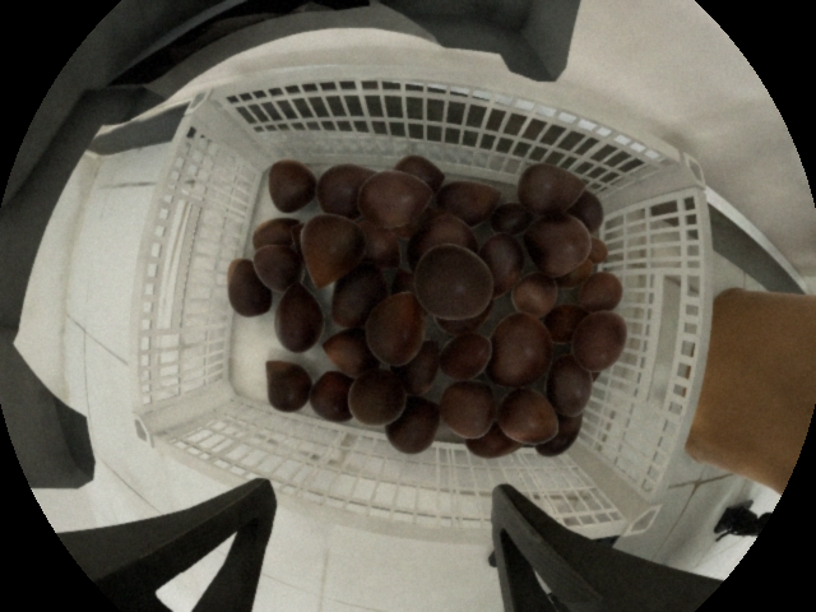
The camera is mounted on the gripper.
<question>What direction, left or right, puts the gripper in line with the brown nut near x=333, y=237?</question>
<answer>left</answer>
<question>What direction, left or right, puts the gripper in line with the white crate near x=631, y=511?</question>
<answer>right</answer>
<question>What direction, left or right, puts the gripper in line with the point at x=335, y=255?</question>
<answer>left</answer>
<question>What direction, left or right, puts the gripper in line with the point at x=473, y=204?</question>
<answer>right</answer>
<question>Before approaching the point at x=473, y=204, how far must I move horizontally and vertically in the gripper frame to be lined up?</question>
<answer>67 millimetres to the right / 122 millimetres up</answer>
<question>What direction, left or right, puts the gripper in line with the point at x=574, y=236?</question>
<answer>right</answer>
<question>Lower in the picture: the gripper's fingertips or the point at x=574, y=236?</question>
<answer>the gripper's fingertips</answer>
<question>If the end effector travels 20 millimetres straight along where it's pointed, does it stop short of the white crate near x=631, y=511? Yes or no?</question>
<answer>yes</answer>
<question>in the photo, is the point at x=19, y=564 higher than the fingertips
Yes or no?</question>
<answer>no</answer>
